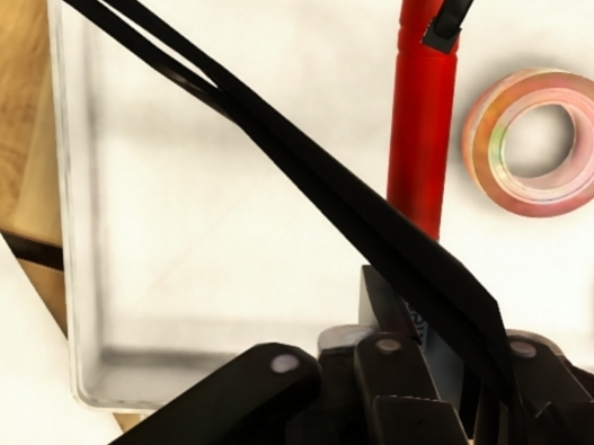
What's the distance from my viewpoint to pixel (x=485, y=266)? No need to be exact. It's 24 centimeters away.
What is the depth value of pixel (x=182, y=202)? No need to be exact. 23 centimeters or so.
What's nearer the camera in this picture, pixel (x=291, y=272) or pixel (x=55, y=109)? Pixel (x=55, y=109), by the look of it.
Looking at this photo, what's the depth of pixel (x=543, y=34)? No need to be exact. It's 22 centimeters away.
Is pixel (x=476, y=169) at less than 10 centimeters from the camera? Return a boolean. False
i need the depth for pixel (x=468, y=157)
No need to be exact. The camera is 22 centimeters from pixel (x=468, y=157).
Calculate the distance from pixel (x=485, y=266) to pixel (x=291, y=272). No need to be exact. The distance is about 7 centimeters.
